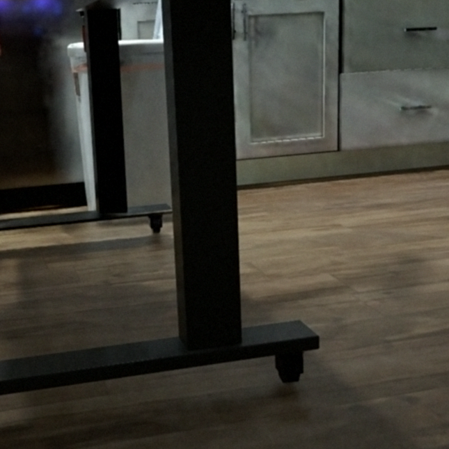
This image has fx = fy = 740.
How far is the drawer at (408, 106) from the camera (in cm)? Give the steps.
Actual span ≈ 29.6 cm
Edges: (406, 69), (411, 144)
Span in the image = sqrt((411 - 406)^2 + (144 - 69)^2) = 75 px
Depth = focal length * actual span / span in the image = 740 * 29.6 / 75 = 292.1 cm
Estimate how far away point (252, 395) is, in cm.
121.3
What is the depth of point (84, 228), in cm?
235.8
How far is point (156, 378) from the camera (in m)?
1.291
